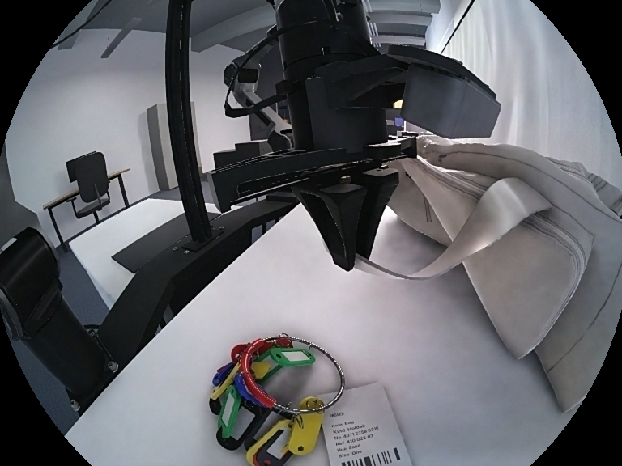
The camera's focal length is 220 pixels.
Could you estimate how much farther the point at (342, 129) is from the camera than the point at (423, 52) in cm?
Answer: 5.9
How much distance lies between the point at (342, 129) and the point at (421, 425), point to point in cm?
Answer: 20.8
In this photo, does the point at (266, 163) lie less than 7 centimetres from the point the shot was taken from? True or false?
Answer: false
